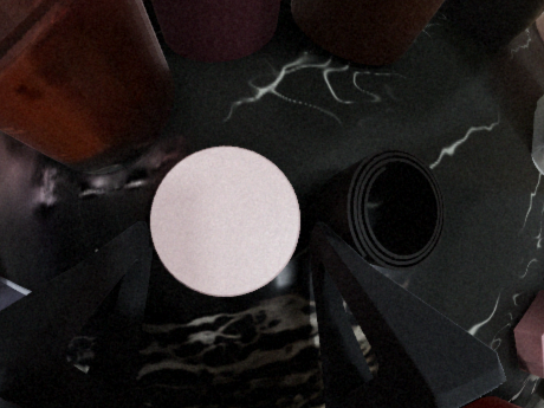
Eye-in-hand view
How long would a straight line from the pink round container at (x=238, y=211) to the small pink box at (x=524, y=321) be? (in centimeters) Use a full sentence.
A straight line from the pink round container at (x=238, y=211) to the small pink box at (x=524, y=321) would be 20.3 centimetres long.
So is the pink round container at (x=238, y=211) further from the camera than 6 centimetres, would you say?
Yes
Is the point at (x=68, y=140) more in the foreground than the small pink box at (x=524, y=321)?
Yes
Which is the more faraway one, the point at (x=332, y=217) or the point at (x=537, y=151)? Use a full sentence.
Comparing the point at (x=332, y=217) with the point at (x=537, y=151), the object at greater depth is the point at (x=537, y=151).
